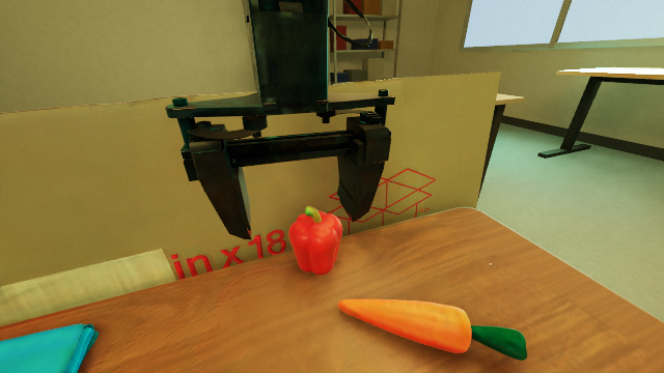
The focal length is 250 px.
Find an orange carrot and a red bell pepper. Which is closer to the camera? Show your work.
Orange carrot: pixel (457, 338), depth ≈ 15.9 cm
Red bell pepper: pixel (316, 257), depth ≈ 21.5 cm
Compare the depths: 15.9 < 21.5
Closer to the camera: orange carrot
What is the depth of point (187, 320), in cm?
19.9
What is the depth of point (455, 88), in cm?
27.8
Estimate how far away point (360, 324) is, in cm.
19.2
